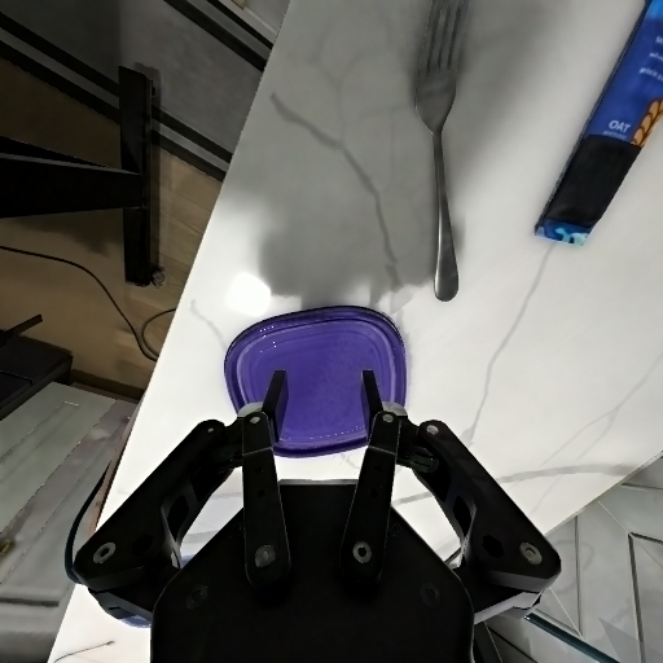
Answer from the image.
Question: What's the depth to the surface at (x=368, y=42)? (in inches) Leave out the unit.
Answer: 6

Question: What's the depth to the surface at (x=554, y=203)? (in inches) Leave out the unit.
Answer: 8

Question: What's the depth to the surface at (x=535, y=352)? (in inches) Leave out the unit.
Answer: 11

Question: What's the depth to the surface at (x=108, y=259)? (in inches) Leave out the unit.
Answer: 41

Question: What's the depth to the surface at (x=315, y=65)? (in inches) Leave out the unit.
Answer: 6

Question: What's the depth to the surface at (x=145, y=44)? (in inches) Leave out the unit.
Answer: 31

